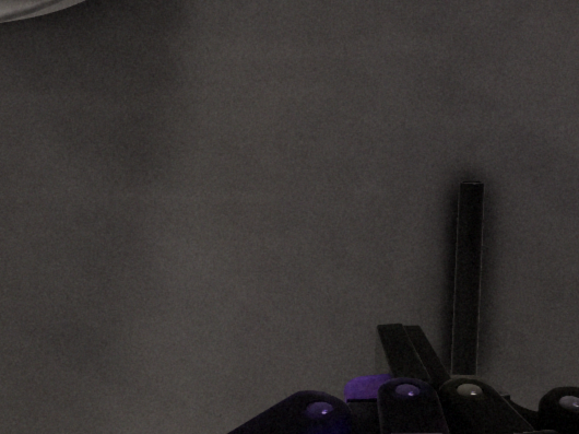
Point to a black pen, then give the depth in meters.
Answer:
(474,218), 0.227 meters

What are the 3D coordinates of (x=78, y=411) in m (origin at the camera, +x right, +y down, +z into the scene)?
(-0.092, 0.085, 0.255)

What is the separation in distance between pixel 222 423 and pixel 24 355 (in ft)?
0.292

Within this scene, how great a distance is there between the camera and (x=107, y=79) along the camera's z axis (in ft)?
0.746

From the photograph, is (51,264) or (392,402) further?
(51,264)

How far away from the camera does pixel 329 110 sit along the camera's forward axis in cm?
22.9

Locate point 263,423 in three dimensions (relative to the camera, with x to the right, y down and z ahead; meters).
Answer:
(-0.005, 0.038, 0.107)

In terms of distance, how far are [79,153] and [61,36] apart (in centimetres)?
4.4

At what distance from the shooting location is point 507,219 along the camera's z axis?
0.237m

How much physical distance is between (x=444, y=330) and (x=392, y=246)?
0.140ft

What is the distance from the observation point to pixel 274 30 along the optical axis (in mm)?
224

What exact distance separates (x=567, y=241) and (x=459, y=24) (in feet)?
0.313

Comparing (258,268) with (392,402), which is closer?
(392,402)

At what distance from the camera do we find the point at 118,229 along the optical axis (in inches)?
9.40

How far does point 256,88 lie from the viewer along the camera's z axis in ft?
0.747

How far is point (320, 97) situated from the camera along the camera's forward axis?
0.228 m

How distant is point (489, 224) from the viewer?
237mm

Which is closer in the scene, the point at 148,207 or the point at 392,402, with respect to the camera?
the point at 392,402
